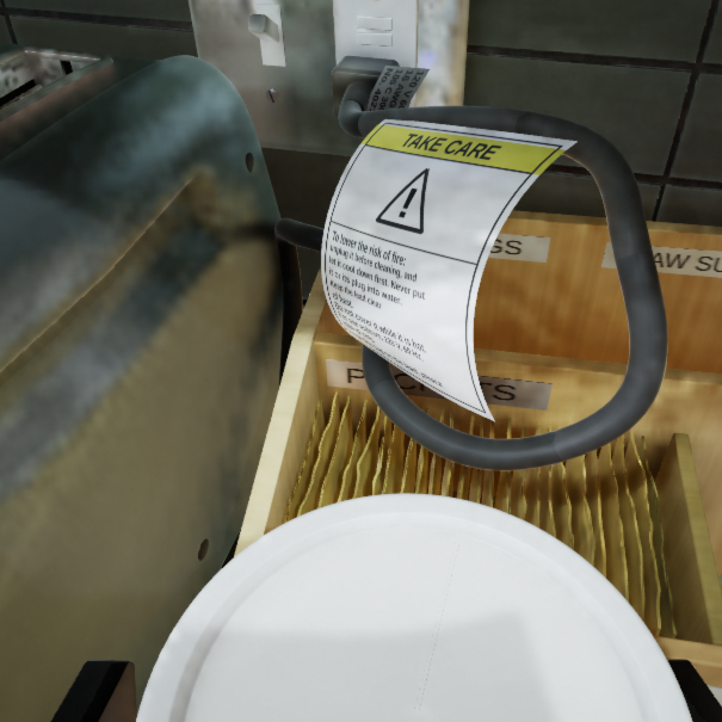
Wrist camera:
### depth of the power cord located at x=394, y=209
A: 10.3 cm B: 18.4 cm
B

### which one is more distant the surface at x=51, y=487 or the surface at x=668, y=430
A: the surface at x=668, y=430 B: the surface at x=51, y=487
A

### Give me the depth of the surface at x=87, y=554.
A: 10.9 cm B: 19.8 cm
B

